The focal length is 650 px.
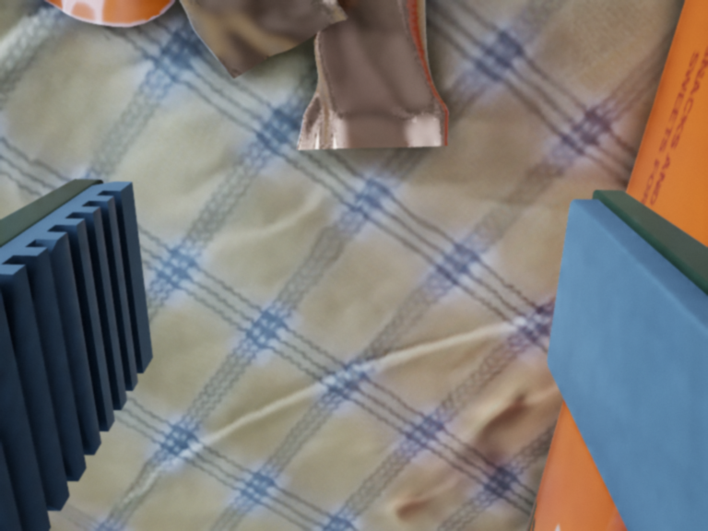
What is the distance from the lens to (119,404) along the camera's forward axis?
0.075 metres

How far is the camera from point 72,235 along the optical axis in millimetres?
63

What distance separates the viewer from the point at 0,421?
0.051 meters

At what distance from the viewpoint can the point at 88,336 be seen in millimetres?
67

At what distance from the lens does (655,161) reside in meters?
0.148

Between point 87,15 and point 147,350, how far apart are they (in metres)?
0.101

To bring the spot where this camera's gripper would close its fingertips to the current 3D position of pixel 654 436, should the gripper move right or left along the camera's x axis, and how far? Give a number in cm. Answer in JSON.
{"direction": "right", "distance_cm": 2.6}

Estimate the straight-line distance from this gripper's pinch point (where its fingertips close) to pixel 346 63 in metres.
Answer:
0.081

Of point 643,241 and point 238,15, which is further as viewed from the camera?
point 238,15

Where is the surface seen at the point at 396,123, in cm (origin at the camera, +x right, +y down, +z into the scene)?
(1.0, -3.4, 15.5)

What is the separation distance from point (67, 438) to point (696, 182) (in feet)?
0.376

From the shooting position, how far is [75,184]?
0.247 feet

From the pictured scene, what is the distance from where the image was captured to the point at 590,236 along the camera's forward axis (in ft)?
0.227

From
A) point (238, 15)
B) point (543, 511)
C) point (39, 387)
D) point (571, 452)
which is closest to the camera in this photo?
point (39, 387)

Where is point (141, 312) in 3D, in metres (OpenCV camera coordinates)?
(-0.027, 0.006, 0.082)

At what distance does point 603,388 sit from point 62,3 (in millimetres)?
147

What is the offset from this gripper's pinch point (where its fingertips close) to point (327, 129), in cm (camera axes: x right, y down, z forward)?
(-0.5, -3.4, 7.5)

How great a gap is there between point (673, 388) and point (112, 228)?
0.188 ft

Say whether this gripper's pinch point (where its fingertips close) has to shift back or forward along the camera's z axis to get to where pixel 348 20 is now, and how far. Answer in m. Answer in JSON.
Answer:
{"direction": "forward", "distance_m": 0.060}

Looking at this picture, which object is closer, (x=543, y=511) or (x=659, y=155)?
(x=659, y=155)

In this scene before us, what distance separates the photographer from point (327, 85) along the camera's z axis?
150 millimetres

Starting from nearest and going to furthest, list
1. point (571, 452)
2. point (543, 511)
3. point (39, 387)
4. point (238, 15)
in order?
point (39, 387) < point (238, 15) < point (571, 452) < point (543, 511)

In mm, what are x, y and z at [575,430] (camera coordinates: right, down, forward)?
(56, 42, 163)

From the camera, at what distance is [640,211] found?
0.226 ft

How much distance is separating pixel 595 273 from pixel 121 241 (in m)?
0.053

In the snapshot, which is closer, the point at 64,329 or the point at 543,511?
the point at 64,329
